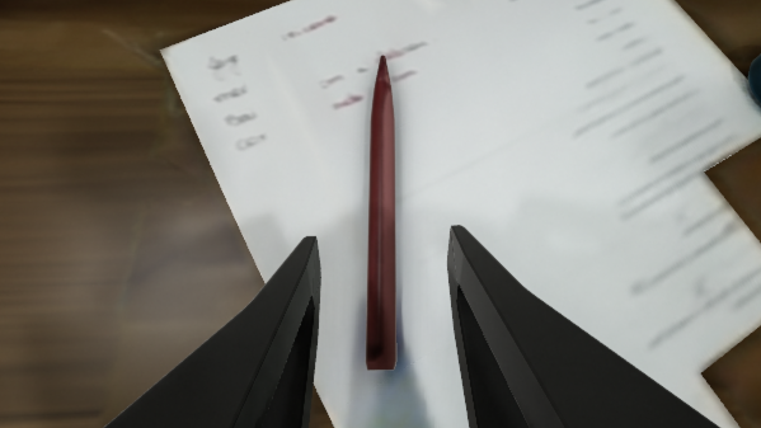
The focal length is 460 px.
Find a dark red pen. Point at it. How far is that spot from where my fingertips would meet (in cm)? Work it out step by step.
Where the fingertips would meet: pixel (383, 249), depth ≈ 11.8 cm
Dark red pen: pixel (379, 297), depth ≈ 14.2 cm
Ahead = object depth − fingertip depth = 14.2 − 11.8 = 2.4 cm
Right of the fingertips ≈ -0.2 cm
Down from the fingertips ≈ 1.9 cm
Distance = √(ahead² + right² + down²) = √(2.4² + (-0.2)² + 1.9²) = 3.1 cm
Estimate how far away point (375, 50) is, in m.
0.187
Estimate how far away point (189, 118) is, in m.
0.173
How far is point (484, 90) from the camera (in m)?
0.183
